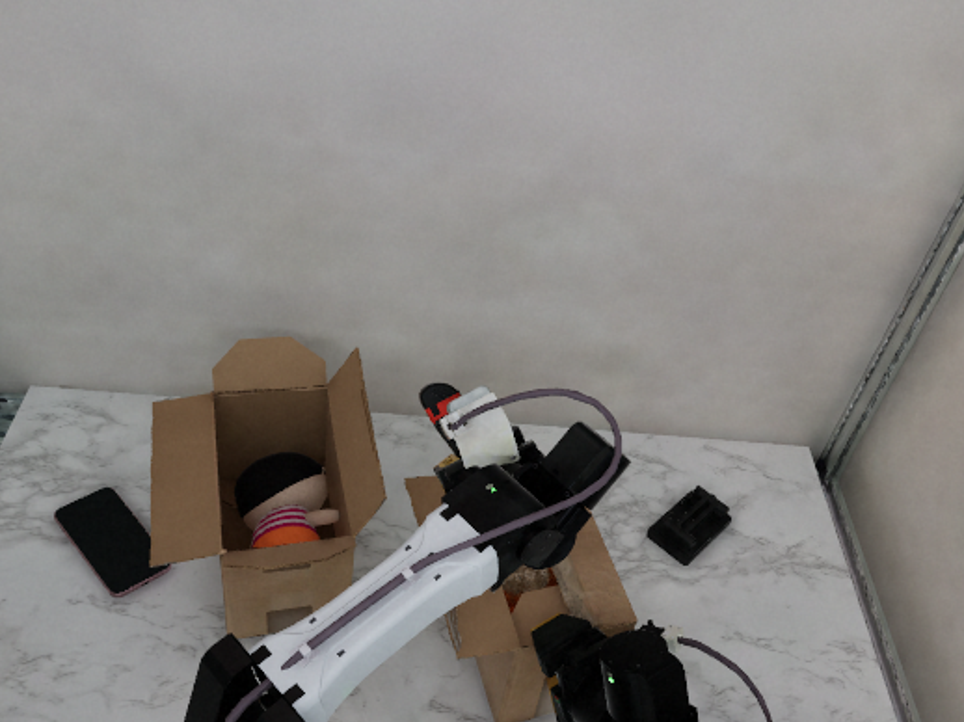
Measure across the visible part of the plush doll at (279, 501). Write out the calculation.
True size ≈ 10.4 cm
Endpoints: (240, 514), (327, 486)
Size in the image = √((327 - 240)² + (514 - 486)²) = 91 px
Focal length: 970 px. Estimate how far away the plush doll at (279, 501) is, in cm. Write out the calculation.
Distance = focal length × true size / size in the image = 970 × 10.4 / 91 = 110.9 cm
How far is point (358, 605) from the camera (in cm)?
68.6
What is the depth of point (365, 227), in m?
1.159
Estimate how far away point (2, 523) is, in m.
1.127
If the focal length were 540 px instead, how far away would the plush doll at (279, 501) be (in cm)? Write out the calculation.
Distance = focal length × true size / size in the image = 540 × 10.4 / 91 = 61.7 cm
